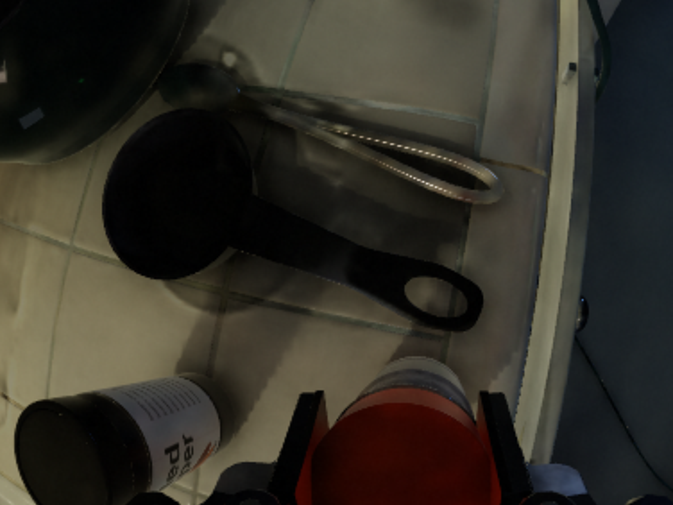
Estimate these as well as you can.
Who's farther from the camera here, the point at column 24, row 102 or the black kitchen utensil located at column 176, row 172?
the black kitchen utensil located at column 176, row 172

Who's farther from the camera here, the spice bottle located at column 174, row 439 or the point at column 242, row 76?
the point at column 242, row 76

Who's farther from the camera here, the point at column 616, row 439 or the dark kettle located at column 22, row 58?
the point at column 616, row 439

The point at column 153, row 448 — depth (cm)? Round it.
14 cm

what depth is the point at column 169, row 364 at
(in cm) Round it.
23 cm

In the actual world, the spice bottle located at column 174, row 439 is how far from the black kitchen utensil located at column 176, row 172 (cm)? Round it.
14 cm

